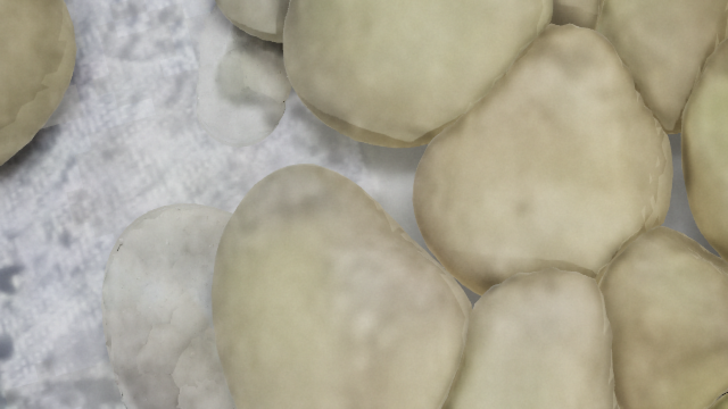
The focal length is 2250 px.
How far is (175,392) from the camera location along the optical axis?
0.59 metres

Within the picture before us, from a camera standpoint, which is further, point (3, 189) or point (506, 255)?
point (3, 189)

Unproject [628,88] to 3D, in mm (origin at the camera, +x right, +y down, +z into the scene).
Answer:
(66, -29, 563)

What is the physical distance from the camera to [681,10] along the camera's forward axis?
1.847 ft

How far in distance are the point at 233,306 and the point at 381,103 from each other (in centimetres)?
6.3

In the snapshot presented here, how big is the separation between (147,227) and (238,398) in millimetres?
66

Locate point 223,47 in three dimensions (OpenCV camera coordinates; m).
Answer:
(-0.038, -0.043, 0.610)

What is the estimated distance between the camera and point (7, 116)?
1.911 ft

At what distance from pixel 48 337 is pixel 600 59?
0.17m

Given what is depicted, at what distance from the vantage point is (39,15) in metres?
0.58

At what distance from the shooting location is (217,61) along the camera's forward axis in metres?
0.61

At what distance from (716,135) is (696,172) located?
0.50 inches

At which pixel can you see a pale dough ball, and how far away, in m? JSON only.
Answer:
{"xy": [334, 258], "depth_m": 0.550}

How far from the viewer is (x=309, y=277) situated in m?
0.55

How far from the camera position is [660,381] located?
1.794 feet

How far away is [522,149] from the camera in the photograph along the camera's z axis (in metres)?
0.56

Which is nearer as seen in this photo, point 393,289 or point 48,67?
point 393,289
